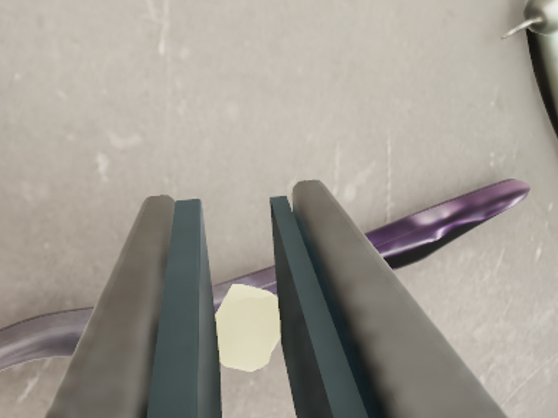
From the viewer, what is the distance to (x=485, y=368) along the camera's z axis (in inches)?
7.57

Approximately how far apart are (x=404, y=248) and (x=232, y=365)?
0.08m

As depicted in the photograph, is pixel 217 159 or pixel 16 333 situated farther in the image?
pixel 217 159

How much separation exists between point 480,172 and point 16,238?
0.392 ft

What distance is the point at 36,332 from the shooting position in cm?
11.8

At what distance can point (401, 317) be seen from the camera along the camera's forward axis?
4.5cm

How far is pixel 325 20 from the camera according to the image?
14.5 centimetres

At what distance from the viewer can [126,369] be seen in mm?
41

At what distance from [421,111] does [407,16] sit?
23mm

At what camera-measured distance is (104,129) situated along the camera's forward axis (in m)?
0.13

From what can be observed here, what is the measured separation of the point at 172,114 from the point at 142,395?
9.9cm

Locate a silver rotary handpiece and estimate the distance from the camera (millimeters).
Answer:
[552,6], 159 millimeters

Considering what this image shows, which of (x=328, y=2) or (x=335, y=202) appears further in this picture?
(x=328, y=2)

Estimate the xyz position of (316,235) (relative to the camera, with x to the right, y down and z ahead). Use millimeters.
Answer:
(4, 3, 61)

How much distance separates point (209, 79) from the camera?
0.14m

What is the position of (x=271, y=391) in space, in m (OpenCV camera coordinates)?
(-0.002, 0.045, 0.158)

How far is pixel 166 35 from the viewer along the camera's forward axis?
129 mm

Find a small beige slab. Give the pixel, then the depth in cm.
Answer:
(255, 316), 7.9 cm
